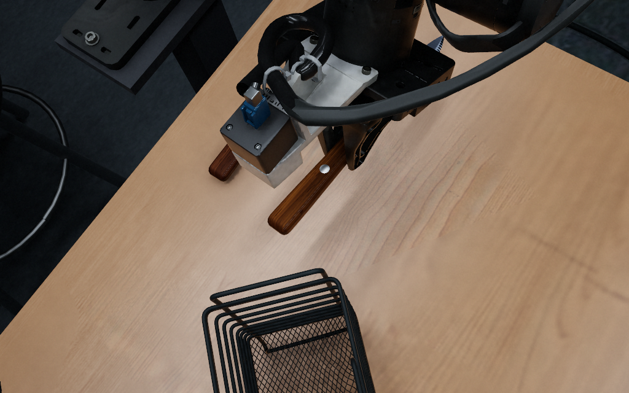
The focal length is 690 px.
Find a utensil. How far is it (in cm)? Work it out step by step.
Position in the image: (298, 204)
Edges: (303, 178), (321, 194)
Apparent size = √((321 − 303)² + (194 − 178)²) = 24 px
True size ≈ 1.7 cm
Depth = focal length × true size / apparent size = 690 × 1.7 / 24 = 48.9 cm
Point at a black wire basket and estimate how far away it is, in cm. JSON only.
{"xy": [357, 346], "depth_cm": 39.7}
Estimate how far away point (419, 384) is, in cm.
49.1
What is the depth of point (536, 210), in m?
0.525
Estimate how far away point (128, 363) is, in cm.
52.2
